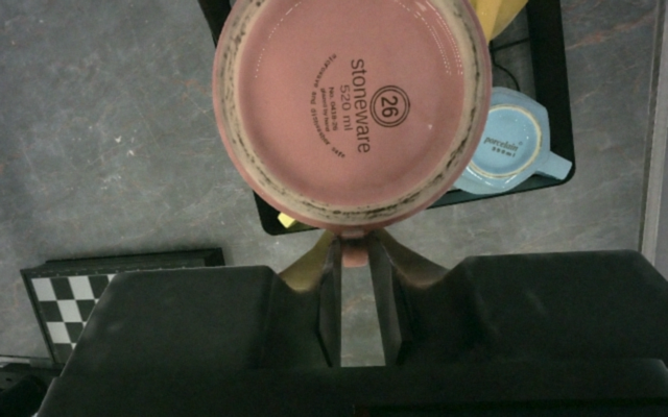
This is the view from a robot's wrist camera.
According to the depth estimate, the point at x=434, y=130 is 94 mm from the camera.
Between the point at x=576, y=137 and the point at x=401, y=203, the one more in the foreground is the point at x=401, y=203.
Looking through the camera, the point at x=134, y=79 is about 393 mm away.
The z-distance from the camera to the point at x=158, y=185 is 419 mm.
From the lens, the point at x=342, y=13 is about 86 mm away.
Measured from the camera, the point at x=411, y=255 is 94 mm away.
